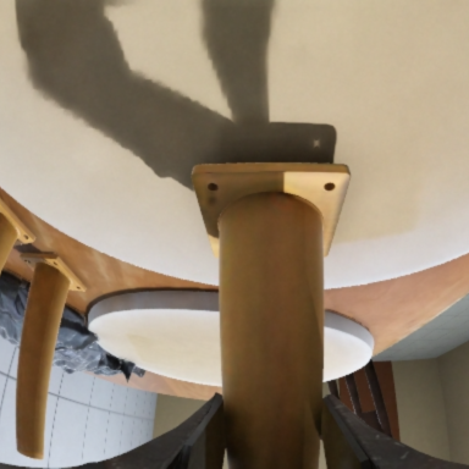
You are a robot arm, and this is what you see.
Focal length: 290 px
Question: how to center the jaws on the yellow leg at <33, 395>? left or right, up or down, how much
Answer: left: 18.9 centimetres / down: 7.2 centimetres

